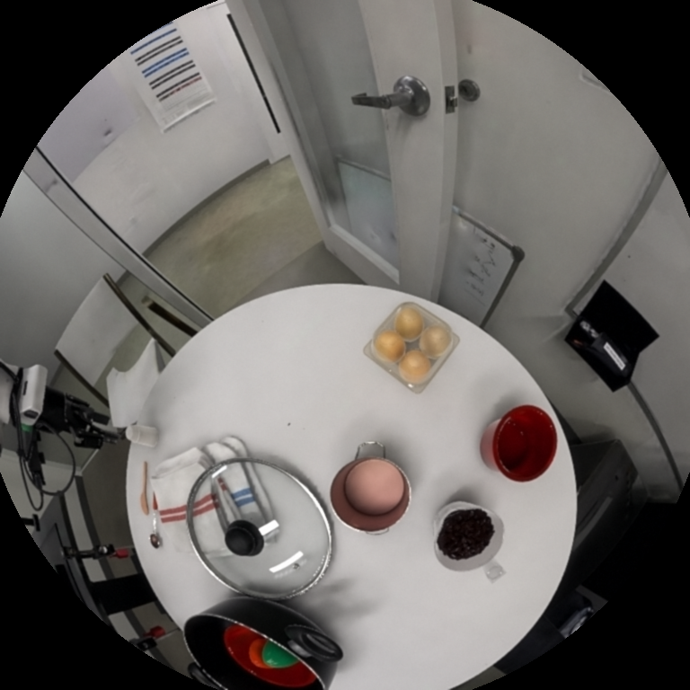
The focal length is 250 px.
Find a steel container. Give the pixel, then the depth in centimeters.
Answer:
[381, 490], 30.7 centimeters

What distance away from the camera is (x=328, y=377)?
1.290 ft

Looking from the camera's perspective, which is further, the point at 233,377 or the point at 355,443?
the point at 233,377

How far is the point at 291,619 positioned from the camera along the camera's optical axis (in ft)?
0.670

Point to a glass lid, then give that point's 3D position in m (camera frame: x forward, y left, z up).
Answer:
(254,508), at (0.290, 0.127, -0.229)

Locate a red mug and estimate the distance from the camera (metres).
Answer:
[526,428], 0.276 metres

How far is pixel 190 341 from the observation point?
0.491 m

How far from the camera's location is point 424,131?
35.4 centimetres

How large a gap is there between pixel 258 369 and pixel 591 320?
0.804m

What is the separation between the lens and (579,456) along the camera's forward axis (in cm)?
56.9

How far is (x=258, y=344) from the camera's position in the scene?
0.447m

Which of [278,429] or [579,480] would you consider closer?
[278,429]

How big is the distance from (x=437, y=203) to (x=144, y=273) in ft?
3.904

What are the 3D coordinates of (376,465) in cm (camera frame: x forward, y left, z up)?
(32.3, -4.4, -16.8)

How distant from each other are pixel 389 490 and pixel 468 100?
0.802 metres

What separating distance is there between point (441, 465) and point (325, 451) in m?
0.167

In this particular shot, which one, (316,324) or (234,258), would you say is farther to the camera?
(234,258)

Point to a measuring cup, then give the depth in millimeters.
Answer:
[498, 571], 167 millimeters

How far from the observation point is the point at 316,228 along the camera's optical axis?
1.611 meters

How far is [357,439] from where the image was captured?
0.346m

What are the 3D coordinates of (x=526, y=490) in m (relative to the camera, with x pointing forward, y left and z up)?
(0.257, -0.262, -0.211)
